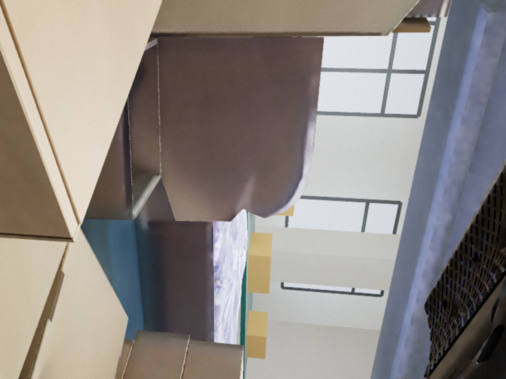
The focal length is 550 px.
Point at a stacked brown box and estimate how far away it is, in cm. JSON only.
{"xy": [147, 362], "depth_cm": 53.8}
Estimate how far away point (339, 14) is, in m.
0.42
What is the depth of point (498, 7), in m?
1.04
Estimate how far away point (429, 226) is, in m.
1.33
